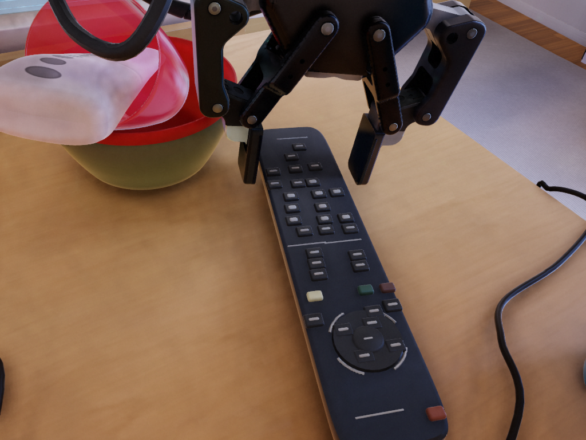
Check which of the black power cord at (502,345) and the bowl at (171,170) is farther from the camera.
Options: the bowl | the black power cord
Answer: the bowl
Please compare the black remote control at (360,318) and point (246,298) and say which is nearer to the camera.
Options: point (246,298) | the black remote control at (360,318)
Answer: the black remote control at (360,318)
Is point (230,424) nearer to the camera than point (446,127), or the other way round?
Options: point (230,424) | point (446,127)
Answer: point (230,424)
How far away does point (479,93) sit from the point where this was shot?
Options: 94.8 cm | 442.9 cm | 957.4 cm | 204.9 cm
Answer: 204.9 cm
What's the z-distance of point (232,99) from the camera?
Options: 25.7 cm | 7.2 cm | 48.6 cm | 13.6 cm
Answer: 25.7 cm
